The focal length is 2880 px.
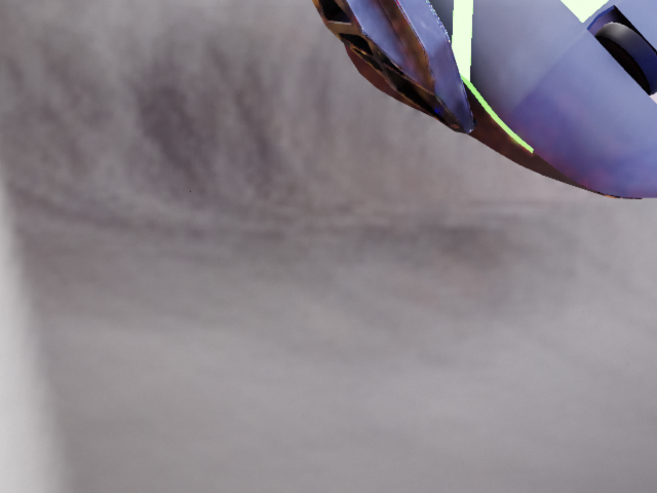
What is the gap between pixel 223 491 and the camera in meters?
0.685

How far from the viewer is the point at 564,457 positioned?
2.234 feet

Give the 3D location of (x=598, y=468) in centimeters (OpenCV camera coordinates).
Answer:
(6.4, 5.2, 67.8)

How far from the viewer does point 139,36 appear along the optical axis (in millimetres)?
762

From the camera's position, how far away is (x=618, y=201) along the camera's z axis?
0.719 metres

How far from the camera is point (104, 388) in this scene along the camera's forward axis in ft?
2.308

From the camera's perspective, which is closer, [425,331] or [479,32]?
[479,32]

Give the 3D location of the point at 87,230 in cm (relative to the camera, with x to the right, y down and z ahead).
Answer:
(-6.1, -0.4, 73.0)

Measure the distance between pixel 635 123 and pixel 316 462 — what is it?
11.2cm

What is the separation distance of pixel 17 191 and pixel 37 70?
0.127 ft

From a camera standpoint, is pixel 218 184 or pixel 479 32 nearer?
pixel 479 32

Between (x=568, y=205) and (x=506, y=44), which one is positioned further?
(x=568, y=205)

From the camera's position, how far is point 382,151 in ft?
2.409

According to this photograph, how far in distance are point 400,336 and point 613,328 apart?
5.2 cm

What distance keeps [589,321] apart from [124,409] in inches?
4.53

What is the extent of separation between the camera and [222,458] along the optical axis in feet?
2.262

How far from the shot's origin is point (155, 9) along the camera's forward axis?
767mm

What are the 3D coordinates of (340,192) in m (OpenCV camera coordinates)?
(0.003, -0.014, 0.729)

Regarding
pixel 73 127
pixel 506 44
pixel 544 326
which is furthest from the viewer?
pixel 73 127

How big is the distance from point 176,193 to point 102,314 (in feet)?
0.129

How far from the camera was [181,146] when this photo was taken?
0.741m

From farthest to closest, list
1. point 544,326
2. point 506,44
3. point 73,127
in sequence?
point 73,127, point 544,326, point 506,44
